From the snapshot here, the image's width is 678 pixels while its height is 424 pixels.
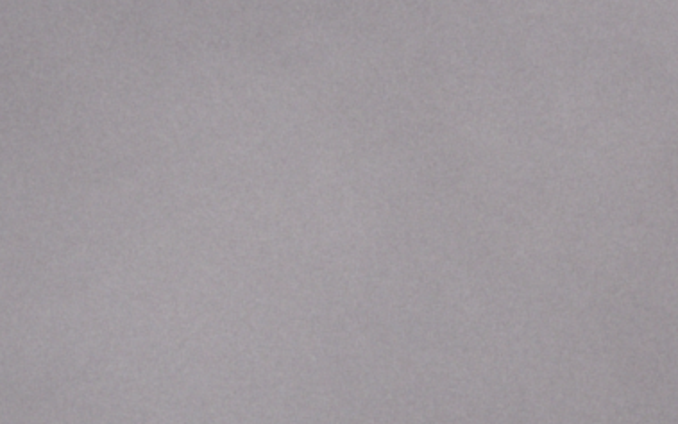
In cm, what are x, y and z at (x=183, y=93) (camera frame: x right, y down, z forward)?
(-7.6, -5.8, 69.0)

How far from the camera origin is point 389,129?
28.64 inches

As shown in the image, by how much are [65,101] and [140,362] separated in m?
0.13

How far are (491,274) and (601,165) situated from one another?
0.09 meters

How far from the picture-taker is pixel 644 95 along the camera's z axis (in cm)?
78.8

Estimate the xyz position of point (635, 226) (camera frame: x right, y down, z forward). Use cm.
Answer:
(16.1, 0.8, 77.2)

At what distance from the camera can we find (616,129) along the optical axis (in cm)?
77.8

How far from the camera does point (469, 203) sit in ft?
2.42

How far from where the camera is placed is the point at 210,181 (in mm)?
688

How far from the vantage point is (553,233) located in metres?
0.75

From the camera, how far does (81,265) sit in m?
0.66

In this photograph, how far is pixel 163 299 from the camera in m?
0.67

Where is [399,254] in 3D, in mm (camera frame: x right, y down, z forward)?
(31, 22, 718)

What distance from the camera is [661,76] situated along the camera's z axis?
2.606 feet

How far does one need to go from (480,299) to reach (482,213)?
45mm
